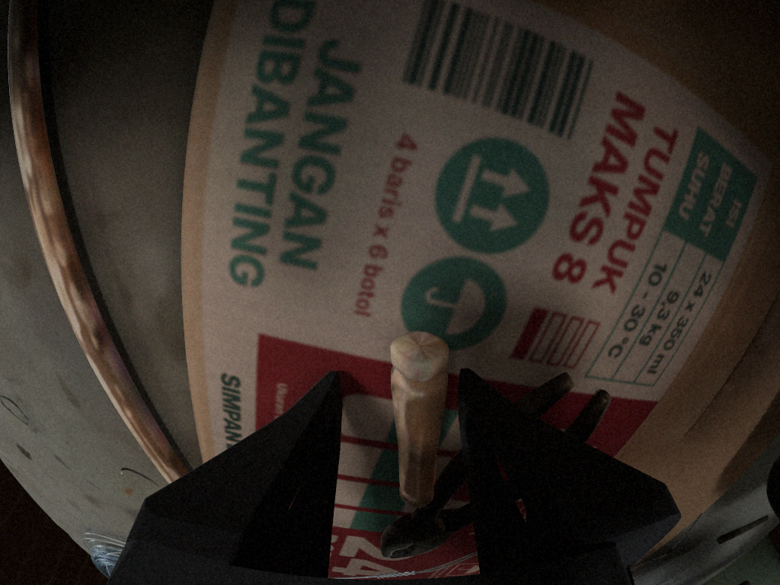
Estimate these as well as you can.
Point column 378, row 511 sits 3.7 inches from the gripper's fingertips.
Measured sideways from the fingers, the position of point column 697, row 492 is 9.8 inches right.
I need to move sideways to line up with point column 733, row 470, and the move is 11.4 inches right.
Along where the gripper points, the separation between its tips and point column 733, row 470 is 0.3 inches.
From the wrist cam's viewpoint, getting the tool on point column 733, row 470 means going down.
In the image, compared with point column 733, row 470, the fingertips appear higher.
